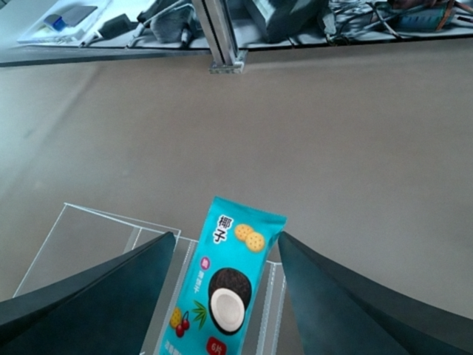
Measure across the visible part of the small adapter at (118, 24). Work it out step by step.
True size ≈ 10.7 cm
Opposite edges: (99, 33), (130, 20)
Size in pixels = √((130 - 99)² + (33 - 20)²) = 34 px
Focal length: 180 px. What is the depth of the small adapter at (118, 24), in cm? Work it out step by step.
Depth = focal length × true size / size in pixels = 180 × 10.7 / 34 = 56.6 cm
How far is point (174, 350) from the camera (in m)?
0.104
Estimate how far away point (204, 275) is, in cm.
11.4
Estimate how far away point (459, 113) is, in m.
0.230
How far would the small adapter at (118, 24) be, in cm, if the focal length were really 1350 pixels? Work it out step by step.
Depth = focal length × true size / size in pixels = 1350 × 10.7 / 34 = 424.9 cm
